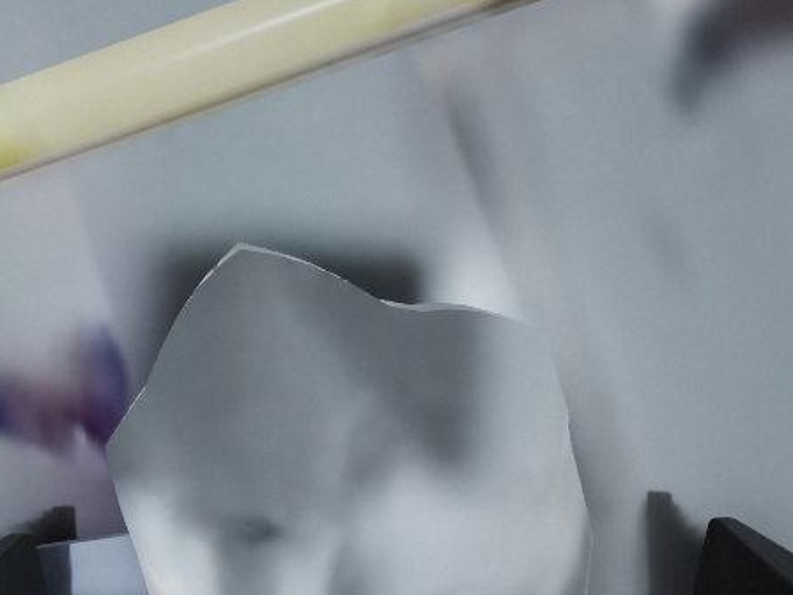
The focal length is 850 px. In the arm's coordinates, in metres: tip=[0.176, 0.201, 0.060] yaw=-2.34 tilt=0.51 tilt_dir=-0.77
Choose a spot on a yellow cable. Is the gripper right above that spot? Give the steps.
Yellow cable: pixel (108, 82)
Going straight down, the gripper lands at: (369, 535)
Offset right in the image ≈ -0.039 m
Offset up in the image ≈ 0.067 m
Image right, in the arm's axes = (cos(yaw), sin(yaw)) = (cos(-2.34), sin(-2.34)) = (-0.696, -0.718)
Image up, in the arm's axes = (-sin(yaw), cos(yaw)) = (0.718, -0.696)
Move = offset right * image right + offset up * image up = -0.039 * (-0.696, -0.718) + 0.067 * (0.718, -0.696) = (0.075, -0.019) m
New position = tip + move = (0.176, 0.201) + (0.075, -0.019) = (0.251, 0.182) m
Distance to move = sqrt(0.075^2 + (-0.019)^2) = 0.077 m
Lined up (within 0.02 m)? 0.077 >= 0.02, so no
